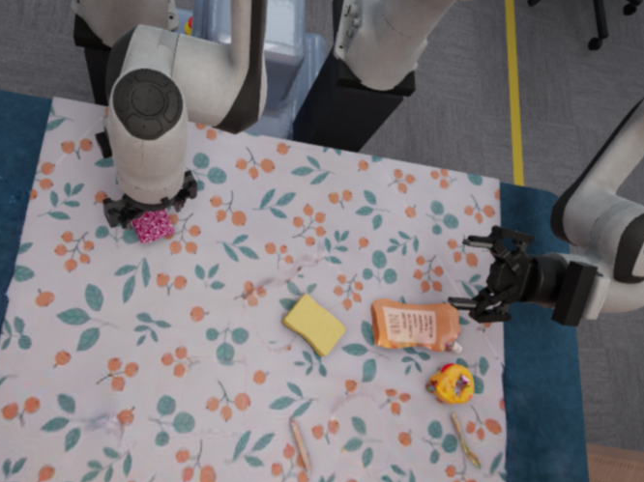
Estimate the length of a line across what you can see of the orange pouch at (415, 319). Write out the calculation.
Physical size ≈ 8.3 cm
Endpoints: (413, 346), (417, 305)
Size in the image = √((417 - 413)² + (346 - 305)²) = 41 px
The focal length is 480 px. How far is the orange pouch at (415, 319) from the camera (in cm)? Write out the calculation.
Distance from the camera = focal length · physical size / size in the image = 480 · 8.3 / 41 = 97.2 cm
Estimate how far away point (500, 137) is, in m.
2.057
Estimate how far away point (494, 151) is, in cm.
203.3
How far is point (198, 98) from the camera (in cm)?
55.6
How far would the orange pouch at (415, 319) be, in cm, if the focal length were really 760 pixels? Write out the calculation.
Distance from the camera = focal length · physical size / size in the image = 760 · 8.3 / 41 = 153.9 cm
